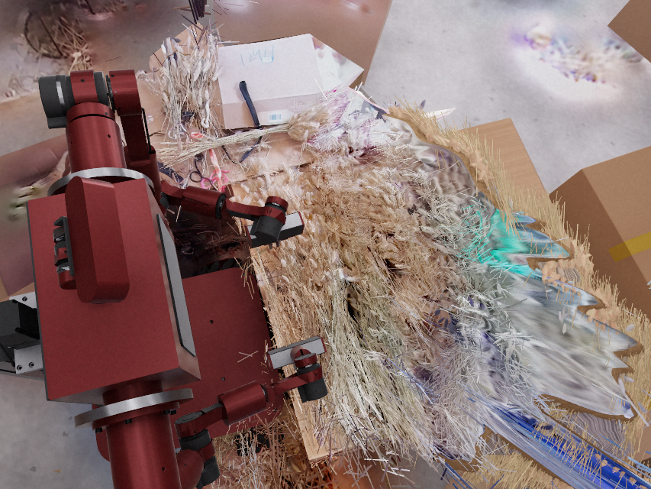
- estimated depth of the point at <394, 331>: 153 cm
- measured distance the point at <110, 321> to the point at <501, 284>: 108 cm
- depth of the point at <110, 321>: 72 cm
- est. distance the point at <307, 175> to the point at <531, 365>: 90 cm
